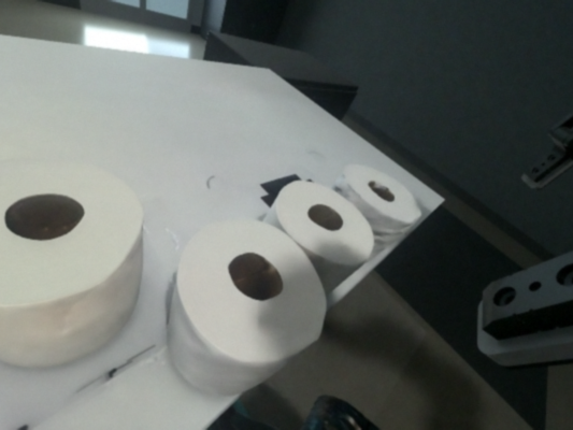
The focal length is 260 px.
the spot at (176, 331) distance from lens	200 millimeters.
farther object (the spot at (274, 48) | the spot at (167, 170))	The spot at (274, 48).
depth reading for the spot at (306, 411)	933 millimeters.
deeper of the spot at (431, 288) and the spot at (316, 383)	The spot at (431, 288).
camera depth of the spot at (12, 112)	361 millimeters.
